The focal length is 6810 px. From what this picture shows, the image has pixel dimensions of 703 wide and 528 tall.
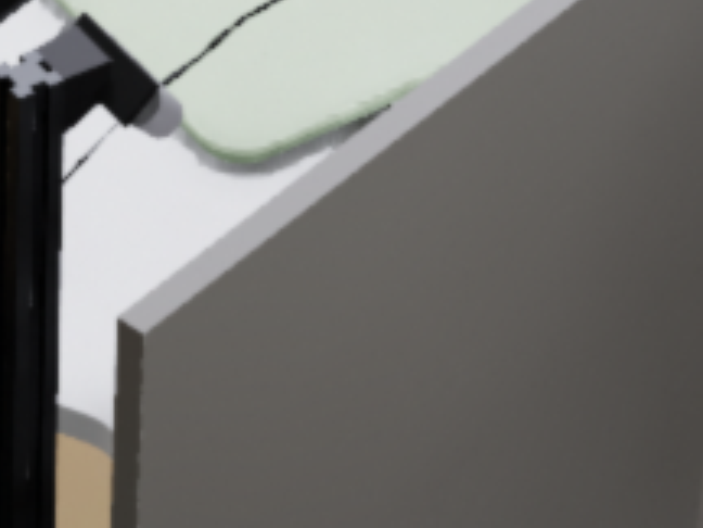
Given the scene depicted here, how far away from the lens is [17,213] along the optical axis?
3.701 metres

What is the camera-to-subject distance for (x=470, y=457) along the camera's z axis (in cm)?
289.3

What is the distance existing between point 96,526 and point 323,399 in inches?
90.74

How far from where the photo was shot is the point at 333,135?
4.336 m

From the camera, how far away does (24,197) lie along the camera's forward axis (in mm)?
3695

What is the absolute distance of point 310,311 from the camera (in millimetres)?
2712

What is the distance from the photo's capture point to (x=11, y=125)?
144.24 inches

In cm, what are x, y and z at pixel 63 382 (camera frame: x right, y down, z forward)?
(-17.6, 7.3, 416.1)

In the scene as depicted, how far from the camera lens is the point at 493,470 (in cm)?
291.6

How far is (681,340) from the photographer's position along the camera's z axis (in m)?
3.005

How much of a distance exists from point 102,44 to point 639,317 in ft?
2.588

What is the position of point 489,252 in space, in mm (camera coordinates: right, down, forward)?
(57, -5, 2813)

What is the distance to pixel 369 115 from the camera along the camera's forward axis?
4.351 m

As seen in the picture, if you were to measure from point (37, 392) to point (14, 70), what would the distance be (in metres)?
0.235

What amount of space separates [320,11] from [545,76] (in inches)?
64.85

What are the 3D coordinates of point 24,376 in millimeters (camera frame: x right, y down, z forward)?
(-182, 63, 3790)
